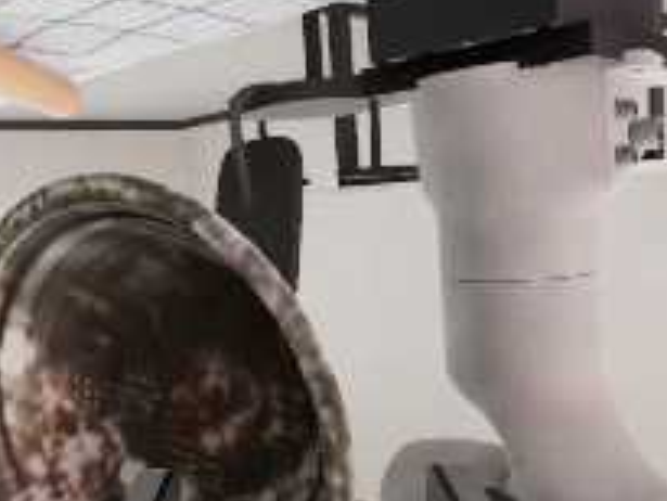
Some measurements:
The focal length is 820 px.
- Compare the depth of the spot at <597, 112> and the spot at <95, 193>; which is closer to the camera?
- The spot at <95, 193>.
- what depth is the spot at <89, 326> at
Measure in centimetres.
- 24.7 centimeters.
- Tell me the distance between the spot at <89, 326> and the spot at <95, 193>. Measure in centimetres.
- 6.7 centimeters.
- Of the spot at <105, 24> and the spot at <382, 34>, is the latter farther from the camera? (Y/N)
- Y.
